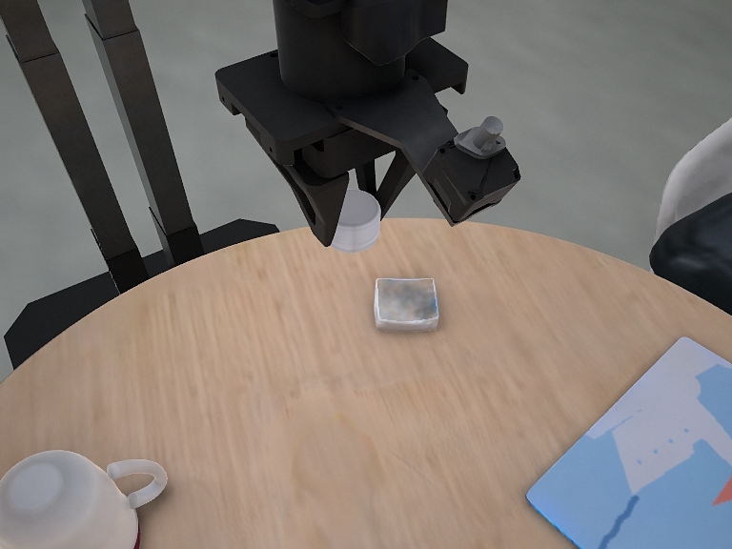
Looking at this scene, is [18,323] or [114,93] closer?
[114,93]

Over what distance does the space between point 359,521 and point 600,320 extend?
32.3cm

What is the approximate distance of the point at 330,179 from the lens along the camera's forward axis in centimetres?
29.9

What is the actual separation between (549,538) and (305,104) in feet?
1.39

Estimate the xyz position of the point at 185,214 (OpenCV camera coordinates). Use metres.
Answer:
(-0.276, -0.091, 1.017)

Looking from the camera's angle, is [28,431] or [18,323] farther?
[18,323]

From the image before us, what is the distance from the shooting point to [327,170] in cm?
29.4

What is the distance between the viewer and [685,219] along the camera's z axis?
1028 millimetres

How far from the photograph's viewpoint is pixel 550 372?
64.8 centimetres

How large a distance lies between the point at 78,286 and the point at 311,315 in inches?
35.96

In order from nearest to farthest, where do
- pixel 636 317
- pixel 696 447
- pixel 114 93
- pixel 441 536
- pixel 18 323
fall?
pixel 441 536
pixel 696 447
pixel 636 317
pixel 114 93
pixel 18 323

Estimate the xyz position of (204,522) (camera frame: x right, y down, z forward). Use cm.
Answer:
(-13.4, 20.6, 55.3)

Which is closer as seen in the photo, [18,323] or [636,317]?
[636,317]

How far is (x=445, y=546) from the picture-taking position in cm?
53.9

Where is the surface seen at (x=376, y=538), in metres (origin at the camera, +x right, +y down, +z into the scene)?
(0.008, 0.215, 0.544)

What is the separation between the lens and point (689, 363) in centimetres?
64.6

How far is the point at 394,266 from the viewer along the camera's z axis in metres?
0.74

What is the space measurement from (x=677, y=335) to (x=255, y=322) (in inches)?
16.92

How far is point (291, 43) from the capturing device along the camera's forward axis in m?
0.28

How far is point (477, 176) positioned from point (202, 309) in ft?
1.68

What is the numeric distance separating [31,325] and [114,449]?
883 mm

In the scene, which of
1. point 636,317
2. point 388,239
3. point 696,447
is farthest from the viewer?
point 388,239

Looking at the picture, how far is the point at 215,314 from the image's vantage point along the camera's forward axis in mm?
697
